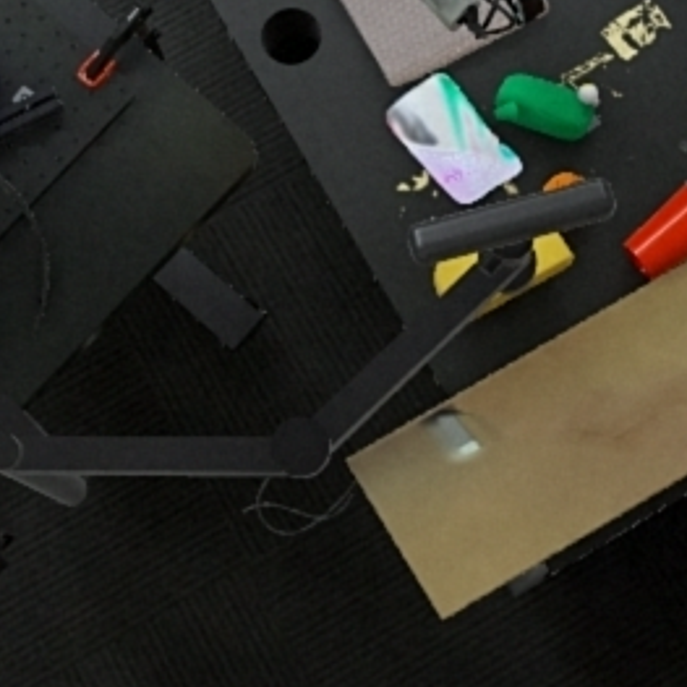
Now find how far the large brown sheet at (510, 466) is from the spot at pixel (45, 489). 0.46 m
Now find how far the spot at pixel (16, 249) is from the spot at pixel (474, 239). 0.63 m
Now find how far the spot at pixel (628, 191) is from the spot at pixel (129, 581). 1.10 m
